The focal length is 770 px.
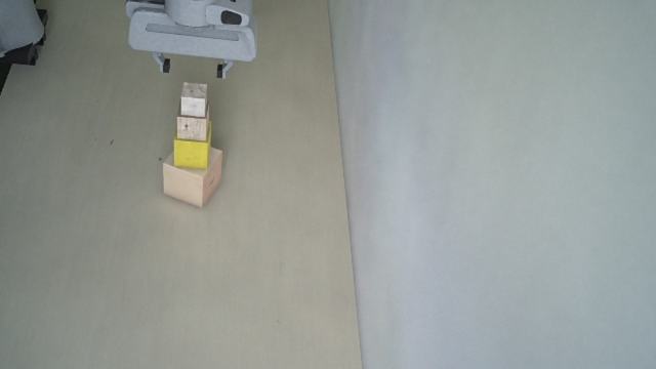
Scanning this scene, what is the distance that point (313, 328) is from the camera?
1272mm

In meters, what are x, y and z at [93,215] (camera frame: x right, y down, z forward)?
(-0.421, 0.056, 1.379)

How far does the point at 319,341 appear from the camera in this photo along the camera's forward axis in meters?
1.256

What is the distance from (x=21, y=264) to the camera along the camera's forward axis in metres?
1.284

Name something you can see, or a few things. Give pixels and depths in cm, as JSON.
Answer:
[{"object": "smallest wooden cube", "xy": [193, 103], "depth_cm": 128.8}, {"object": "largest wooden cube", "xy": [205, 181], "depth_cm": 139.1}, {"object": "medium small wooden cube", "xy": [195, 129], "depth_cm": 132.4}, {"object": "yellow cube", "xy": [188, 157], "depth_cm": 136.3}]

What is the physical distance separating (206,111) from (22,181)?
1.263ft

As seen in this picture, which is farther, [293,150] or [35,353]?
[293,150]

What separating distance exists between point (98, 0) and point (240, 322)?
38.44 inches

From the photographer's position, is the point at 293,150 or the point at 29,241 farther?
the point at 293,150

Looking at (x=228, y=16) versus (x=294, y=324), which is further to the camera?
(x=294, y=324)

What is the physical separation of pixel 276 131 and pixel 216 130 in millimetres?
123

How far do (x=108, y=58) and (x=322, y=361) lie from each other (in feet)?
2.855

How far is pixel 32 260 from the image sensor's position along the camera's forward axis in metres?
1.293

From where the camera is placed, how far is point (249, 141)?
1568 mm

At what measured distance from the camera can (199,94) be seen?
1288 millimetres

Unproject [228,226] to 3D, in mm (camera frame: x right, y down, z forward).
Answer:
(-183, 76, 1403)

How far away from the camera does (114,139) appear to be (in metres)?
1.521

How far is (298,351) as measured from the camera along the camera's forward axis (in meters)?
1.239
